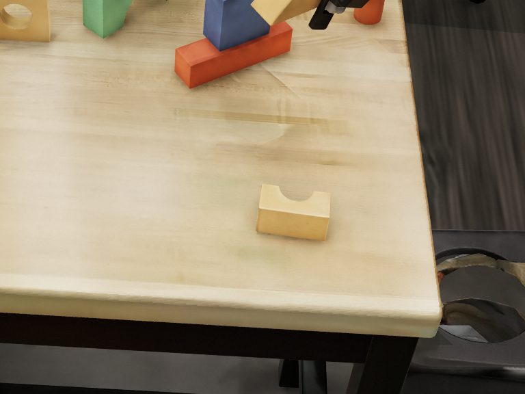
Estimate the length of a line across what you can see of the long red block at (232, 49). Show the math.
Real size ~ 15.6 cm
Edge pixels: (175, 71), (291, 28)
Size in pixels = sqrt((291 - 175)**2 + (71 - 28)**2) = 124 px
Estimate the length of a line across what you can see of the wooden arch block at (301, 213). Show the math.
Real size ~ 7.6 cm
Edge pixels: (258, 207), (329, 217)
Size in pixels = sqrt((329 - 258)**2 + (217 - 207)**2) = 72 px
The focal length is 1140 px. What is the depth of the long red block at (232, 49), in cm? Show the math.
Distance = focal length * real size / size in pixels = 1140 * 15.6 / 124 = 143.4 cm
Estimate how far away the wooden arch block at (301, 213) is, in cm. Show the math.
Distance = focal length * real size / size in pixels = 1140 * 7.6 / 72 = 120.3 cm
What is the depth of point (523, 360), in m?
1.69
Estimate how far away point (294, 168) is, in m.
1.30
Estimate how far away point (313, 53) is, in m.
1.44
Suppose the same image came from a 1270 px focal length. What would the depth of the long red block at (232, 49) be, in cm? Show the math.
Distance = focal length * real size / size in pixels = 1270 * 15.6 / 124 = 159.8 cm
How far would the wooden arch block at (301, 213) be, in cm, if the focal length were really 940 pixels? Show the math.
Distance = focal length * real size / size in pixels = 940 * 7.6 / 72 = 99.2 cm
